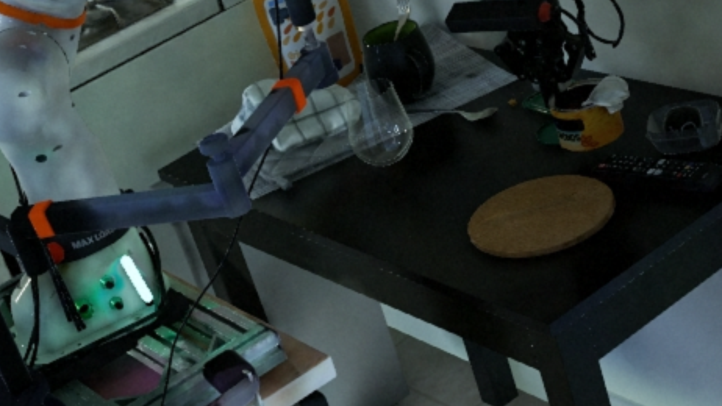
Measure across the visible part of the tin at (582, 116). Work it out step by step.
Actual span ≈ 9.2 cm
Edges: (555, 125), (623, 103)
Span in the image = √((623 - 555)² + (125 - 103)²) = 71 px
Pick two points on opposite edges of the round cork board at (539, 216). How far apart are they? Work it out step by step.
Actual span ≈ 18.2 cm
Edges: (469, 234), (613, 198)
Span in the image = √((613 - 469)² + (234 - 198)²) = 148 px
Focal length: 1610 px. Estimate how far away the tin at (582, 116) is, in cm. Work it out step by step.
Depth = focal length · actual span / span in the image = 1610 · 9.2 / 71 = 208.6 cm
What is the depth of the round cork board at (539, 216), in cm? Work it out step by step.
Depth = focal length · actual span / span in the image = 1610 · 18.2 / 148 = 198.0 cm
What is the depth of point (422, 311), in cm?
205.3
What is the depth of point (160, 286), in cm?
202.5
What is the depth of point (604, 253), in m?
1.89
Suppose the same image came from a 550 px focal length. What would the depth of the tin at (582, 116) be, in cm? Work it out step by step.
Depth = focal length · actual span / span in the image = 550 · 9.2 / 71 = 71.3 cm
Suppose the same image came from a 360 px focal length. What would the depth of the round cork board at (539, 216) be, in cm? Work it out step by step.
Depth = focal length · actual span / span in the image = 360 · 18.2 / 148 = 44.3 cm
